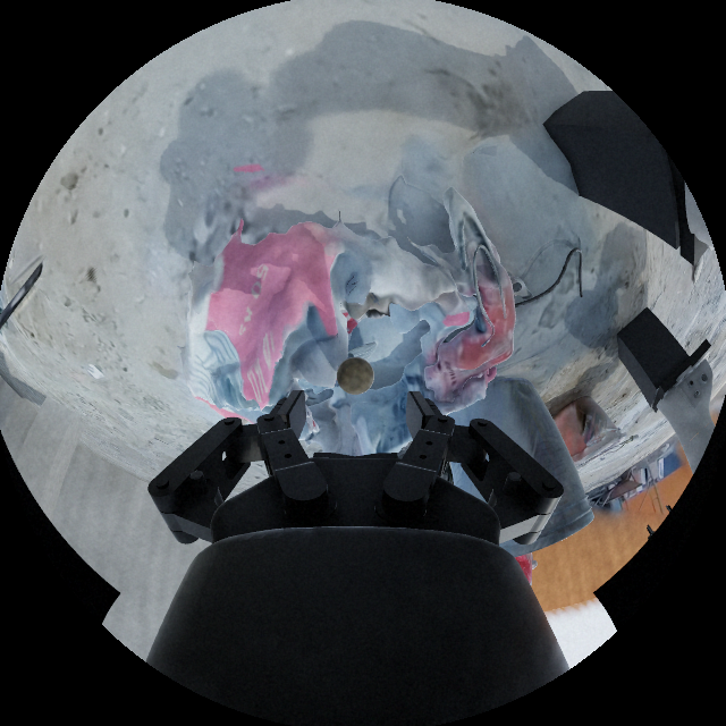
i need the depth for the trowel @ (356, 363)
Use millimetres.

approximately 188 millimeters

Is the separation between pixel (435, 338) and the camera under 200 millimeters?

no

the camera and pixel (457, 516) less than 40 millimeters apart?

no

